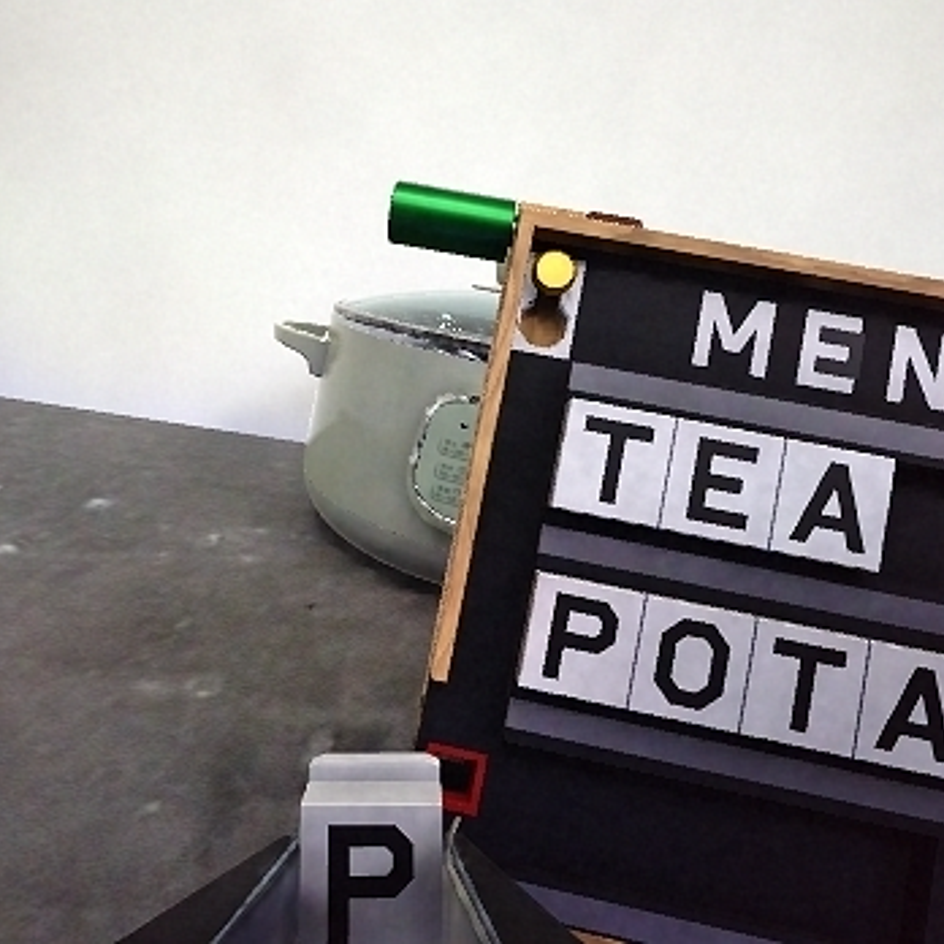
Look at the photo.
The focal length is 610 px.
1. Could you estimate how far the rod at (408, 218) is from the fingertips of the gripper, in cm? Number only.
13.4
